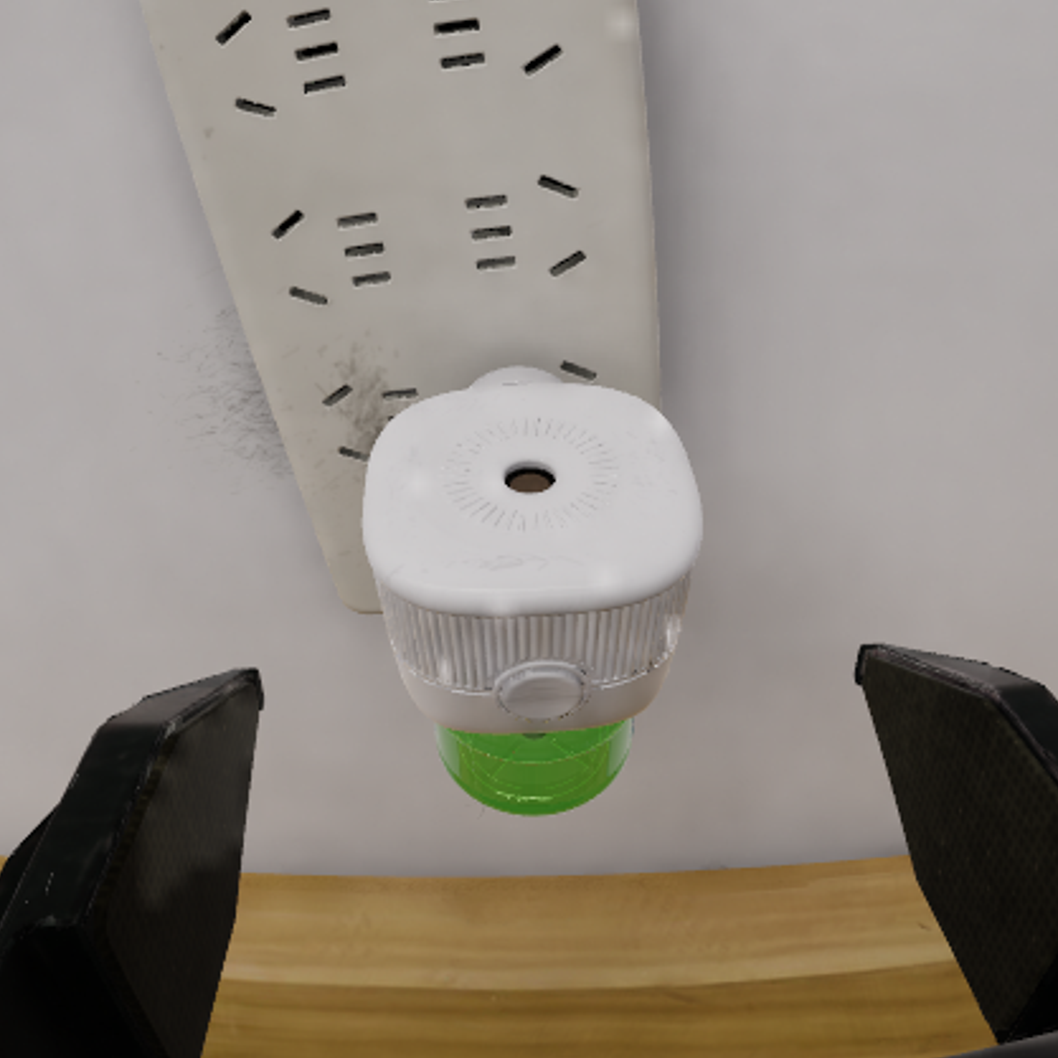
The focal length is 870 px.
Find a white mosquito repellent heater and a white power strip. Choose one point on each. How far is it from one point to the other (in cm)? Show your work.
White mosquito repellent heater: pixel (511, 633), depth: about 13.1 cm
White power strip: pixel (359, 224), depth: about 15.5 cm
Gap in the image plane: about 8.4 cm
Depth gap = 15.5 - 13.1 = 2.4 cm
Distance = sqrt(gap in the image plane^2 + depth gap^2) = sqrt(8.4^2 + 2.4^2) = 8.7 cm
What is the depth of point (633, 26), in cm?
12.4
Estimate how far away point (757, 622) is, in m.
0.274
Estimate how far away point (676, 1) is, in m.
0.144
